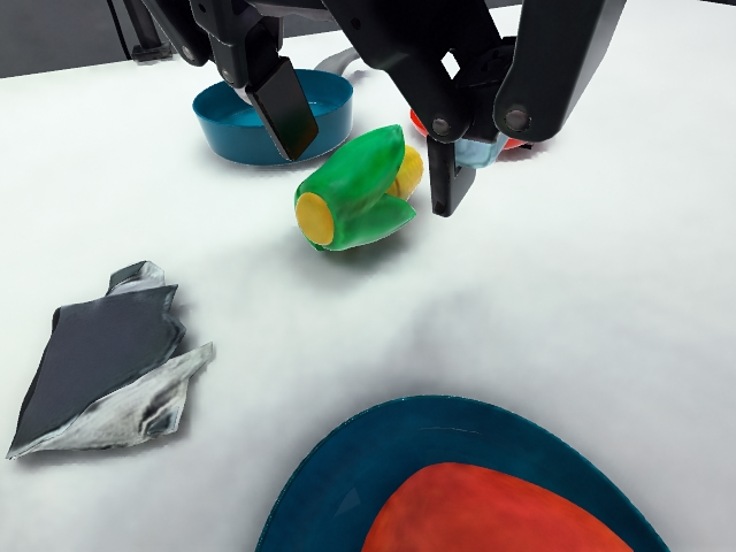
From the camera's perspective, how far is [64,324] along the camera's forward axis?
0.416 feet

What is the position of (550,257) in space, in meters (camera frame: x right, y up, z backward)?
(0.084, 0.009, -0.167)

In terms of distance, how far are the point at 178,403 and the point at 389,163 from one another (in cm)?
12.3

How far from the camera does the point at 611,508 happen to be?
0.303ft

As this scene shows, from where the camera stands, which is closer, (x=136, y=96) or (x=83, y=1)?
(x=136, y=96)

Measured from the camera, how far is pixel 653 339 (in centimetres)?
13.6

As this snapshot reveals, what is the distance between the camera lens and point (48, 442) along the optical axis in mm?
101

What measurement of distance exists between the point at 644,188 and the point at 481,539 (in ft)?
0.725

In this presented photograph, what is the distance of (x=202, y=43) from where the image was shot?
12.4 centimetres

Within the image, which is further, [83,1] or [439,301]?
[83,1]

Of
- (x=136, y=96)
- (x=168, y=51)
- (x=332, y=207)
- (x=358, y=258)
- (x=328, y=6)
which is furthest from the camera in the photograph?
(x=168, y=51)

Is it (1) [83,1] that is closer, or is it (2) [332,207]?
(2) [332,207]

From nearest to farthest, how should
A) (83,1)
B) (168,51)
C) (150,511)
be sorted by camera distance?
(150,511)
(168,51)
(83,1)

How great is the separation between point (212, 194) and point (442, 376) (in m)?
0.170

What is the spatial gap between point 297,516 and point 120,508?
0.054 metres

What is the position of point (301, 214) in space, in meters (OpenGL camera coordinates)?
(-0.029, 0.027, -0.149)

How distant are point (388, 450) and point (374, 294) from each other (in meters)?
0.064

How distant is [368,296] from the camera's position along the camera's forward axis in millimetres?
151

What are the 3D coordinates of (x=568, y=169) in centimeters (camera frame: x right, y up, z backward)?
(12.1, 6.5, -21.9)

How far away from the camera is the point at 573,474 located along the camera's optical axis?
98 millimetres

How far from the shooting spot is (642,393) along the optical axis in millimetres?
121

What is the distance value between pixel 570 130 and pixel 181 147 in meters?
0.282

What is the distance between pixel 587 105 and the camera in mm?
284
